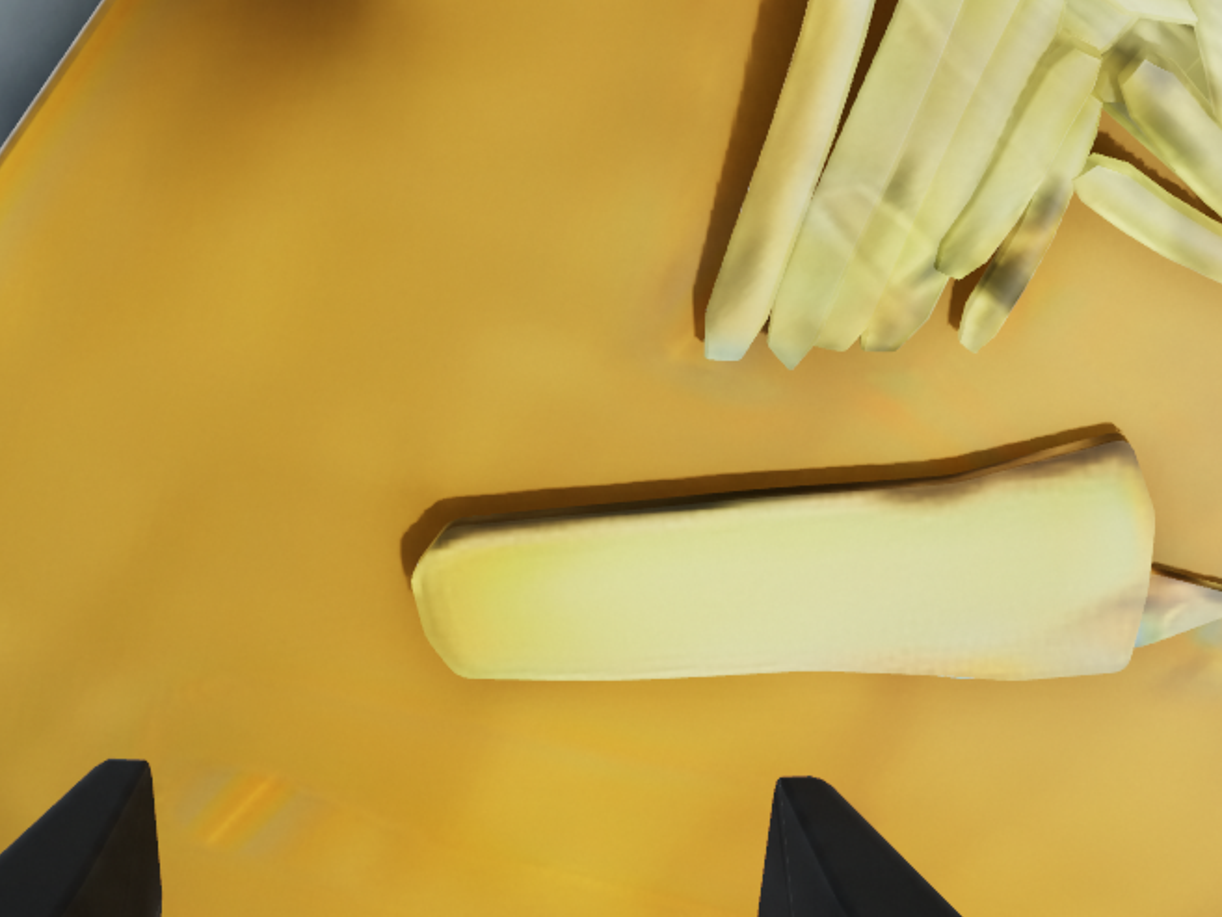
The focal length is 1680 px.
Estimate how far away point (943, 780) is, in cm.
19.4
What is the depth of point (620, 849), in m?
0.20
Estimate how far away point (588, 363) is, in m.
0.18
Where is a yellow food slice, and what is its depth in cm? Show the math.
Pixel: (1042, 560)
Edges: (428, 641), (1152, 547)
Apparent size = √((1152 - 428)² + (641 - 547)²) = 730 px
Physical size ≈ 7.8 cm
Distance from the camera = focal length · physical size / apparent size = 1680 · 7.8 / 730 = 18.0 cm
